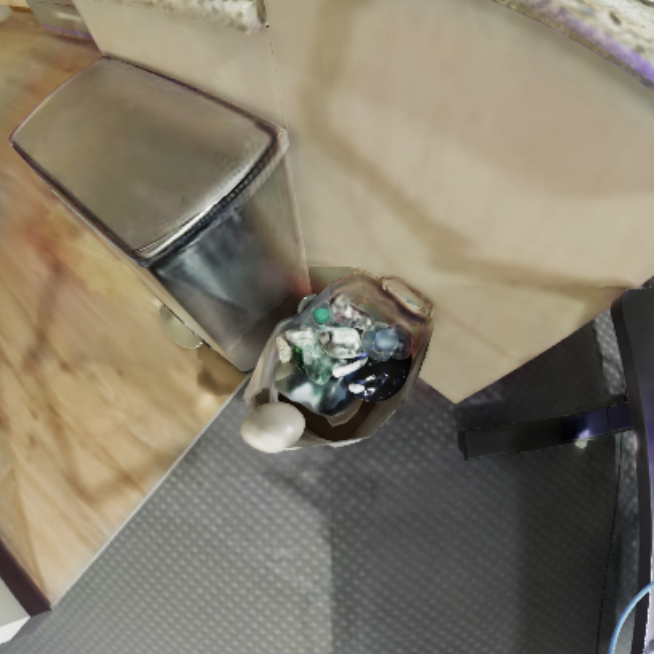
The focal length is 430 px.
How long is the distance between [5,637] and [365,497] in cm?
106.4

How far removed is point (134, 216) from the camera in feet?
1.619

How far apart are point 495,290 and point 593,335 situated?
792 millimetres

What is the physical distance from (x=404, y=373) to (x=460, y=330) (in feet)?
0.441

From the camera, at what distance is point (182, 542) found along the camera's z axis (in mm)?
957

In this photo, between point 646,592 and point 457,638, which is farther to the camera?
point 457,638

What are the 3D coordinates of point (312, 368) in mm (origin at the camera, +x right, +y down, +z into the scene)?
(-25, 73, 754)

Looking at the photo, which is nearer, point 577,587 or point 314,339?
point 314,339

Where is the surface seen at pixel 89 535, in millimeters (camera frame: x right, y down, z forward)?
(-628, 577, 954)

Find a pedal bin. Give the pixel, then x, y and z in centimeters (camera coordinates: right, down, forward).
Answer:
(190, 174), at (-17.0, -19.7, 51.0)

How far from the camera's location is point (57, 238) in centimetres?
125.5

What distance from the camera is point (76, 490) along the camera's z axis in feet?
3.261

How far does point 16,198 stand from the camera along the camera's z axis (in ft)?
4.364

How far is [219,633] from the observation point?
2.882ft

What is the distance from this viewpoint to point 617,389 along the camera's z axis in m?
1.054

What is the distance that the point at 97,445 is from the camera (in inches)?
40.78

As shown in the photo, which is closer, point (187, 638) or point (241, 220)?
point (241, 220)

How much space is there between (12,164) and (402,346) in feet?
5.718
